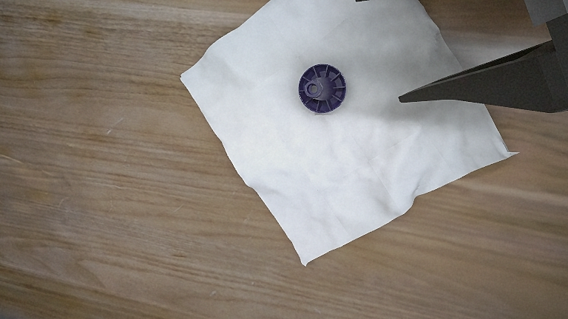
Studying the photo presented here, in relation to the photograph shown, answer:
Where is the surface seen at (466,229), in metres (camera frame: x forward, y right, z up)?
(0.283, 0.142, -0.054)

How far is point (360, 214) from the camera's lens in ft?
0.96

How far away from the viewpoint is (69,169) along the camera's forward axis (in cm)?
36.3

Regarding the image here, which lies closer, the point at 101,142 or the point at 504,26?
the point at 504,26

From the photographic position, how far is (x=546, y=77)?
4.57 inches

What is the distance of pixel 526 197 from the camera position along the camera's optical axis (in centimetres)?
26.9

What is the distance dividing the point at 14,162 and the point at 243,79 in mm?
270

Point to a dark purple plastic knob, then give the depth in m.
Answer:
(328, 94), 0.261 m

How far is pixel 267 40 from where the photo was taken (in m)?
0.29

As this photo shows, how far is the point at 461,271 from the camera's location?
0.29 meters

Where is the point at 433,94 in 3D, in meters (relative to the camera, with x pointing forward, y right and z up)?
(0.163, 0.067, 0.029)

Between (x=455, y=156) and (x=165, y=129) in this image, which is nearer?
(x=455, y=156)

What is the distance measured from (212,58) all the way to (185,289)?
0.22m

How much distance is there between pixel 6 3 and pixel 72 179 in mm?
179

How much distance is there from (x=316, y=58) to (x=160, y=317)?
0.966 feet

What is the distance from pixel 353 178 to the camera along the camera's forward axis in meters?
0.29

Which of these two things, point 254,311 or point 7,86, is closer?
point 254,311

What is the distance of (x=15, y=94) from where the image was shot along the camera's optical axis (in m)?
0.36
